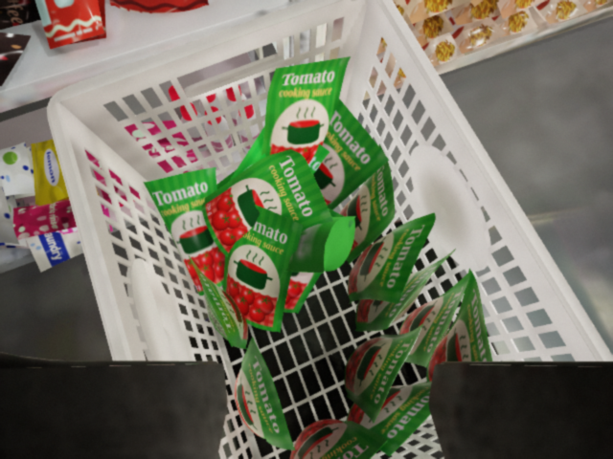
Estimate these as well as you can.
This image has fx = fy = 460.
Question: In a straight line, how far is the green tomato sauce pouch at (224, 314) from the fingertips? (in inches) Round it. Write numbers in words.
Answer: seventeen inches

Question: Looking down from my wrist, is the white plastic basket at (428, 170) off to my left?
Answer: no

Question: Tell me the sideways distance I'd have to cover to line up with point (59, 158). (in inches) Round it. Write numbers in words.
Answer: left: nine inches

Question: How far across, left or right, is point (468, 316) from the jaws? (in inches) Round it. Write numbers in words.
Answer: right: seven inches

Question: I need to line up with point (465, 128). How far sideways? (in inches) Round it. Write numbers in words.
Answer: right: six inches

